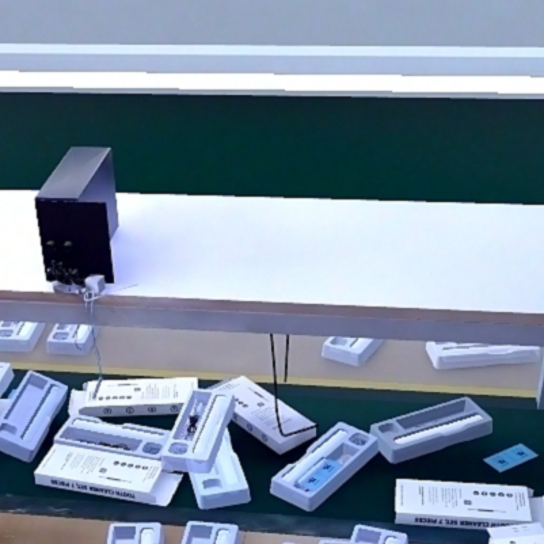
What's the depth to the plastic tray near (120,536) in feet? Use a full sentence.
Answer:
The scene depth at the plastic tray near (120,536) is 6.2 feet.
How long is the white box near (78,467) from one end to the other in feet? Use a full sentence.
Answer:
Measured along its longest side, the white box near (78,467) is about 0.9 feet.
I'd like the distance from the camera to the white box near (78,467). In feet, please. Use a full sentence.
Answer:
Seen from the camera, the white box near (78,467) lies at a depth of 6.7 feet.
